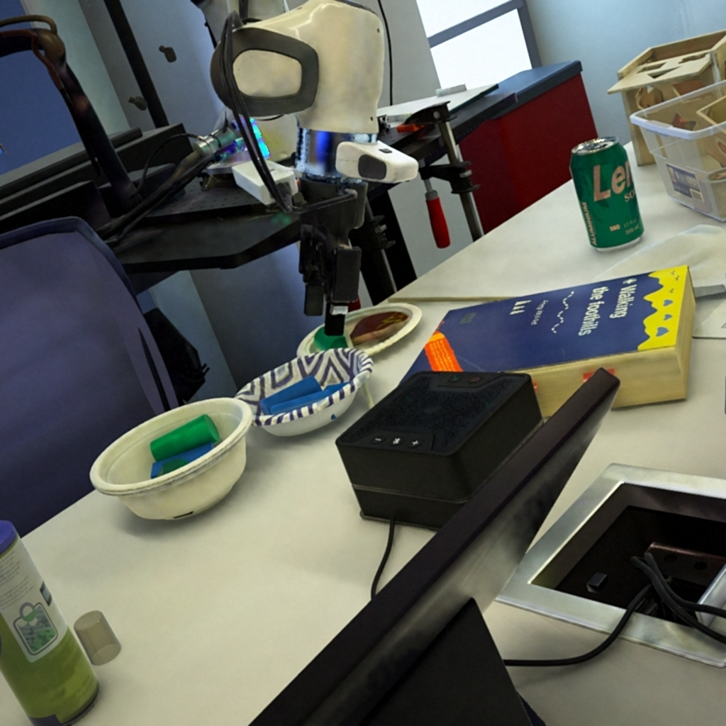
the green cylinder block seen at (202, 425) observed depth: 901 mm
the white bowl seen at (214, 481) camera range: 836 mm
sensor-to-surface at (338, 683) distance: 304 mm
deeper of the tablet seen at (422, 622) and the green soda can seen at (604, 208): the green soda can
the surface at (491, 437) range from camera: 691 mm
range to the surface at (93, 328): 1184 mm
the surface at (200, 174) or the surface at (620, 546) in front: the surface at (620, 546)
